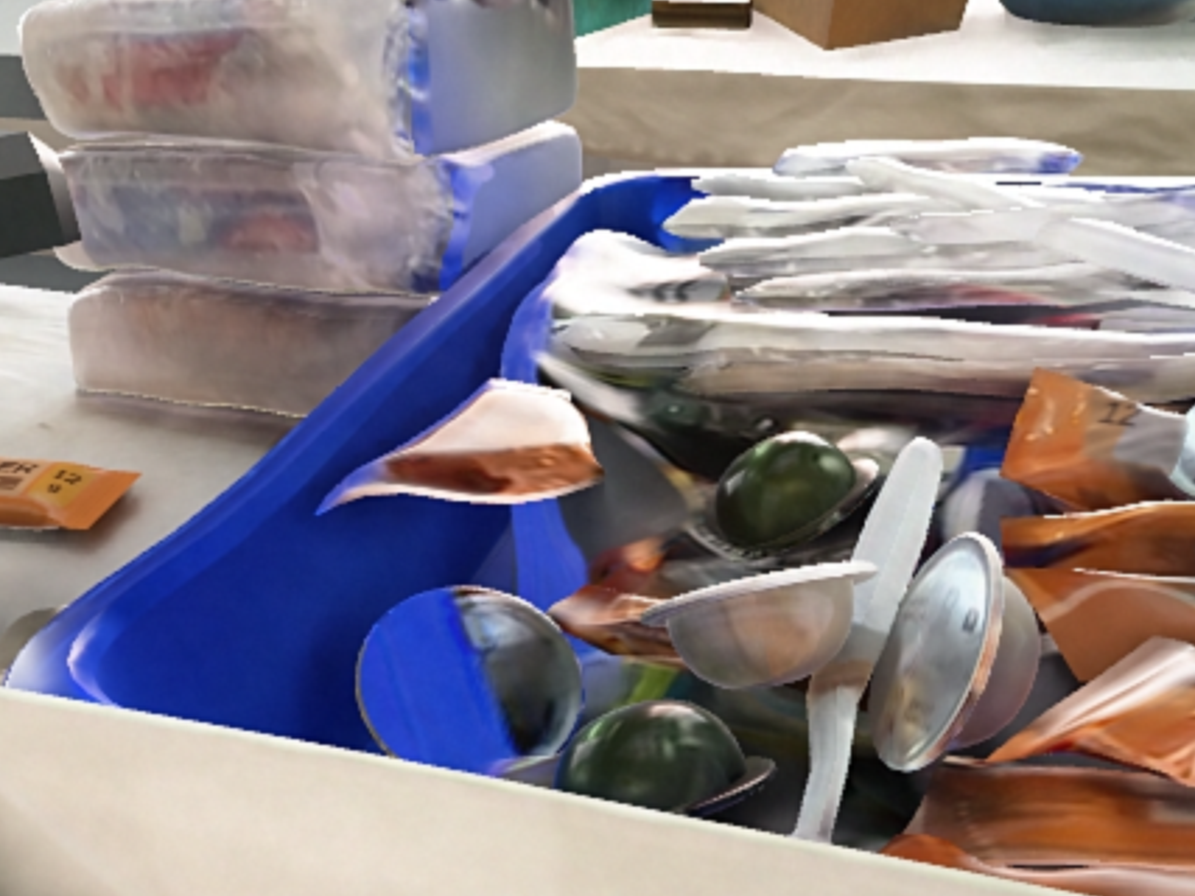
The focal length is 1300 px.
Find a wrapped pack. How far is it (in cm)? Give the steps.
Pixel: (219, 43)
Opposite edges: (36, 95), (576, 40)
Span in pixels = sqrt((576 - 36)^2 + (95 - 40)^2) = 543 px
Real span ≈ 20.9 cm
Depth = focal length * real span / span in pixels = 1300 * 20.9 / 543 = 50.0 cm
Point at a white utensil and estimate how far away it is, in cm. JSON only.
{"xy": [905, 494], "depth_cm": 34.5}
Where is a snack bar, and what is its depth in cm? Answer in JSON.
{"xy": [1126, 536], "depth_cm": 32.2}
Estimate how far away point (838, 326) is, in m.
0.409
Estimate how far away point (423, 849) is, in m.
0.189
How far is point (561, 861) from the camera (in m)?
0.181
